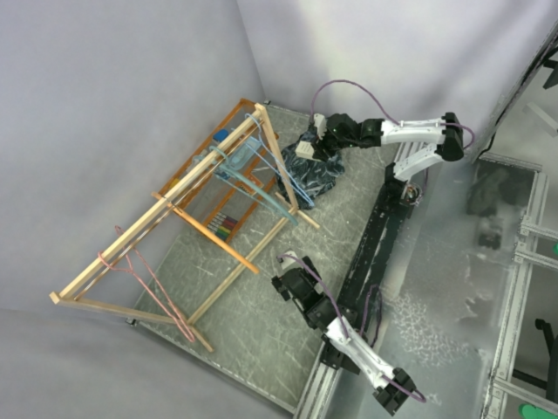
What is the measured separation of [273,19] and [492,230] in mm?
1144

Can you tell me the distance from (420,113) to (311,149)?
1.588 feet

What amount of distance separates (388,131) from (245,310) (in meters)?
0.797

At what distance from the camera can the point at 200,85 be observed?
3.877 ft

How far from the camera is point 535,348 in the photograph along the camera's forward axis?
1.546 meters

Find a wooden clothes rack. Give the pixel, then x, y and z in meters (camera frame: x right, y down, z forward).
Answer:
(93,305), at (-0.412, 0.214, 0.738)

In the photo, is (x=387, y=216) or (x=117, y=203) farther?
(x=387, y=216)

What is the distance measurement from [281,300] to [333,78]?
2.996 ft

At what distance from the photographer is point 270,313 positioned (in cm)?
115.4

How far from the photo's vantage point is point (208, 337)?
1.162 metres

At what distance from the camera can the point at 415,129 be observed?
89.7cm

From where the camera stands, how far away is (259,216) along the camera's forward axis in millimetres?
1331

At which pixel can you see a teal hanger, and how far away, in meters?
(222, 167), 0.827 meters

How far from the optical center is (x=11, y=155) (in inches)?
29.46

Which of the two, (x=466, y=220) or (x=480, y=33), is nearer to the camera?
(x=480, y=33)

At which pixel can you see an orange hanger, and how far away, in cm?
(255, 270), 80.3 cm

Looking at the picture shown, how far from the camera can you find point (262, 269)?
1231 mm

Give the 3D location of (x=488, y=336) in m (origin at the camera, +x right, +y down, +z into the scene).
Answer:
(0.695, 0.420, 0.993)

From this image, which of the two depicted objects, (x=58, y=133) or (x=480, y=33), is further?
(x=480, y=33)

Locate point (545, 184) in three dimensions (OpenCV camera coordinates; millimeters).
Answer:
(1056, -98, 1173)
